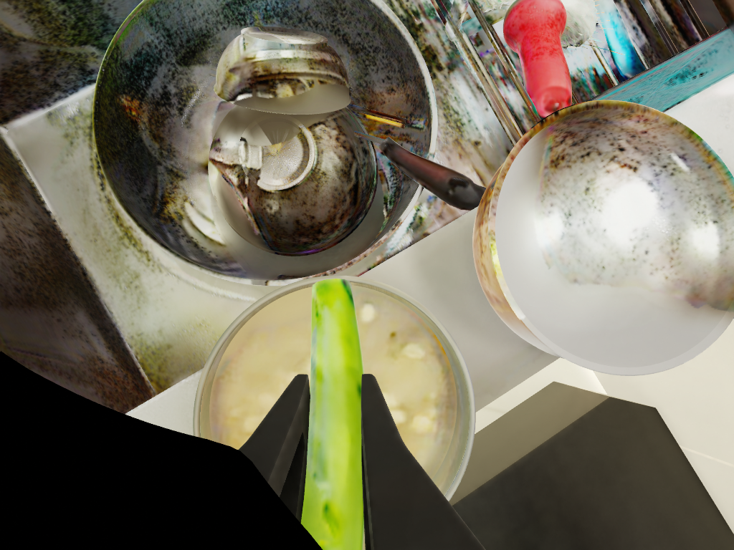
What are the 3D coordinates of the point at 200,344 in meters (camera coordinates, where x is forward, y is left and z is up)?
(0.499, 0.175, -0.073)

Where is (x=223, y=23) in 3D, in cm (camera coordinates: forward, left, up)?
(49.8, 15.0, 26.4)

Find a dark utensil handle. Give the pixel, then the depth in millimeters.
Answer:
[462,193], 403 millimeters

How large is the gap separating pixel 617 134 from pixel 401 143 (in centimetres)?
24.6

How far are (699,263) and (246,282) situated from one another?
33.5 cm

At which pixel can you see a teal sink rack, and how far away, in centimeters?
(651, 84), 35.1 centimeters

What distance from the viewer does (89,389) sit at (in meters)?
0.402

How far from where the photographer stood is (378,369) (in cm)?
26.7

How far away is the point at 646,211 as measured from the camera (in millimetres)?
333

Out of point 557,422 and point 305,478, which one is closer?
point 305,478

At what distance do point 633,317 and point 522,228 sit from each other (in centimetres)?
9.6

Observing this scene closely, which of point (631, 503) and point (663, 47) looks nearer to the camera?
point (663, 47)

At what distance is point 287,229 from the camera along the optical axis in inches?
17.73

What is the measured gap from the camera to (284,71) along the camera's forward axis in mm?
411

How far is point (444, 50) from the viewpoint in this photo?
555 mm

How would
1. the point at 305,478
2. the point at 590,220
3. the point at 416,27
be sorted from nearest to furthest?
the point at 305,478, the point at 590,220, the point at 416,27

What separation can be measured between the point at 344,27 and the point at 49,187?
35.4 centimetres

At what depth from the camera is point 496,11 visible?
0.432 meters

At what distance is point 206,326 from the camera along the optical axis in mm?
502
